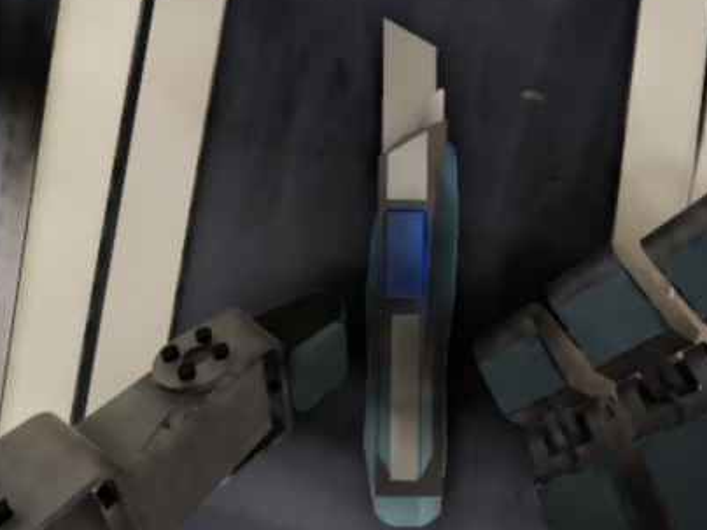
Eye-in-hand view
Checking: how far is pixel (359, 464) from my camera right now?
Approx. 17.5 cm

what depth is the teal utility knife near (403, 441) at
Approx. 15.6 cm

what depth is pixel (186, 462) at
Approx. 11.0 cm

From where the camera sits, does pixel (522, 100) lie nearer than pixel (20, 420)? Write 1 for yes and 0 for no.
1

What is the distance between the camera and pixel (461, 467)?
Approx. 17.1 cm

